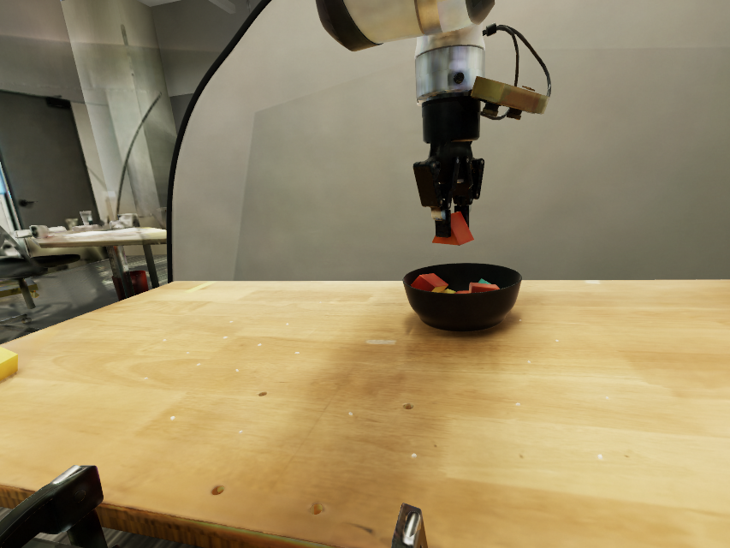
Question: Estimate the distance from the camera to the red triangular block at 462,237. No need to be exact.
Answer: It's 53 cm away.

Question: Along the viewing direction, how far away is the point at 248,173? No need to be exact.
Answer: 122 cm or so.

Question: How far away does the point at 530,396 sit from the point where this was shot? No need to be exact.
Answer: 37 cm.

Question: Would you say the point at 312,503 or the point at 37,397 is farther from the camera?
Answer: Looks like the point at 37,397.

